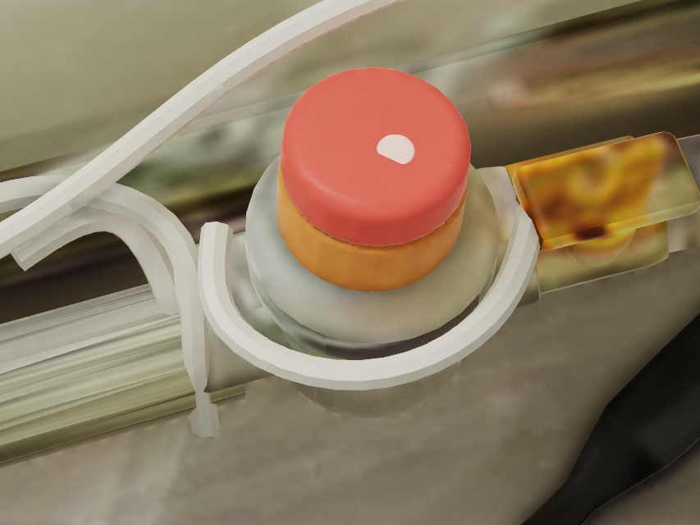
1. the camera and the spot at pixel column 548, row 354 less than 1300 mm apart?
yes
2. Looking at this photo, would you say the spot at pixel column 476, row 285 is nearer to the camera than the spot at pixel column 274, row 451?
yes
3. In this picture, how far from the camera is the spot at pixel column 400, row 95?
about 478 mm
4. How far away from the viewer does the spot at pixel column 144, row 434 sit?
about 597 mm
5. I'd like the distance from the camera to the spot at pixel column 291, row 489.
about 591 mm
